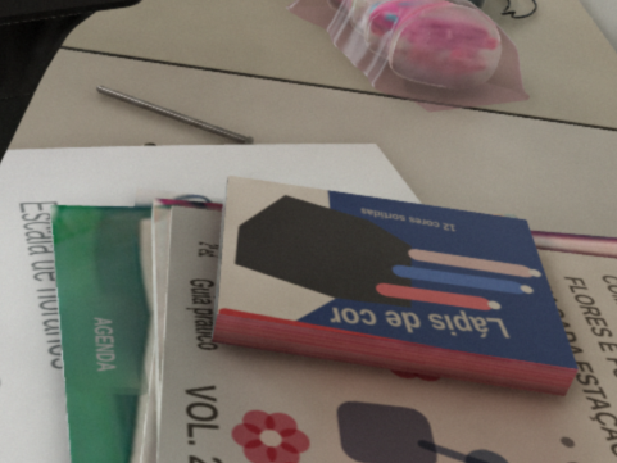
**Question:** The long metal fastener at (169, 114) vs the spot at pixel (121, 321): how much deeper into the scene is the first? Tell me briefly.
**Answer:** My estimate is 5.9 in.

**Question:** depth of the spot at pixel (577, 27)
Tell me briefly.
**Answer:** Looks like 28.2 in.

**Question:** How far would I have to move to get from the long metal fastener at (169, 114) to the spot at pixel (241, 449) in a straight line? Tell me briefly.
**Answer:** Just about 10.0 in.

**Question:** Order the spot at pixel (241, 449) and the spot at pixel (586, 54) by distance to the camera: which is closest? Tell me briefly.
**Answer:** That would be the spot at pixel (241, 449).

**Question:** Find the depth of the spot at pixel (23, 134). Tell me briefly.
**Answer:** The camera is 18.0 in from the spot at pixel (23, 134).

